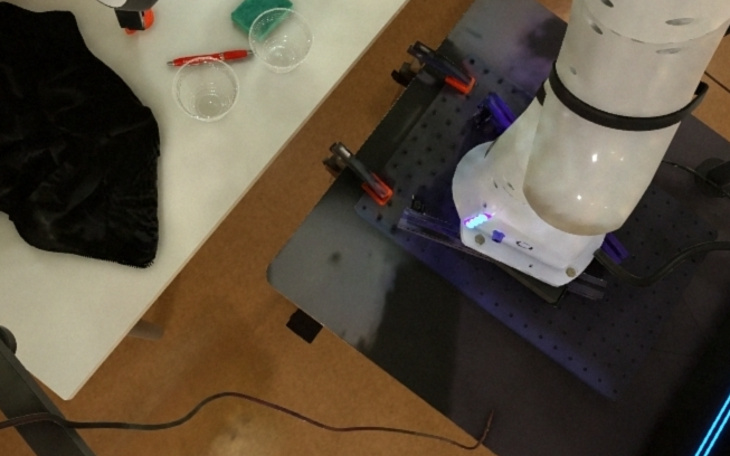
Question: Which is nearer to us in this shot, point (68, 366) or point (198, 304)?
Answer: Measured from the camera, the closer of point (68, 366) and point (198, 304) is point (68, 366).

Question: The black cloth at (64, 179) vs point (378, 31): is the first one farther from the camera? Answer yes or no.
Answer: no

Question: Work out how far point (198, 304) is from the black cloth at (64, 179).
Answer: The distance separating point (198, 304) and the black cloth at (64, 179) is roughly 0.85 m.

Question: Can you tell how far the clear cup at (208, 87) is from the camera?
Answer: From where the picture was taken, the clear cup at (208, 87) is about 1.11 m away.

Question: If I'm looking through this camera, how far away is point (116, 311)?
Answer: The camera is separated from point (116, 311) by 1.04 m.

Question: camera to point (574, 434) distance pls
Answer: The z-distance from the camera to point (574, 434) is 1.01 m.

